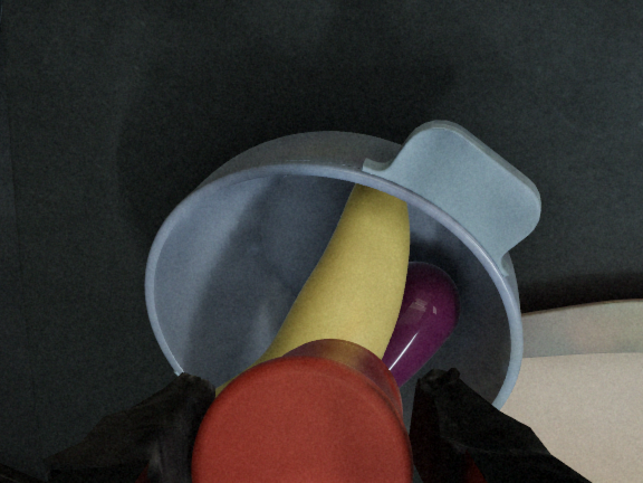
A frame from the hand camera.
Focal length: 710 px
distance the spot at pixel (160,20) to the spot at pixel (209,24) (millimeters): 17
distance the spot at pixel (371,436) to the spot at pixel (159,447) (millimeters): 29
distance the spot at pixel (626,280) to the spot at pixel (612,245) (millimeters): 15
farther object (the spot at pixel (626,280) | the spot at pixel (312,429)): spot at pixel (626,280)
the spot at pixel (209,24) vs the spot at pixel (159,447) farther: spot at pixel (209,24)
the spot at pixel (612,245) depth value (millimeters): 237
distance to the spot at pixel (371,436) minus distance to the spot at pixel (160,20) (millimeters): -137
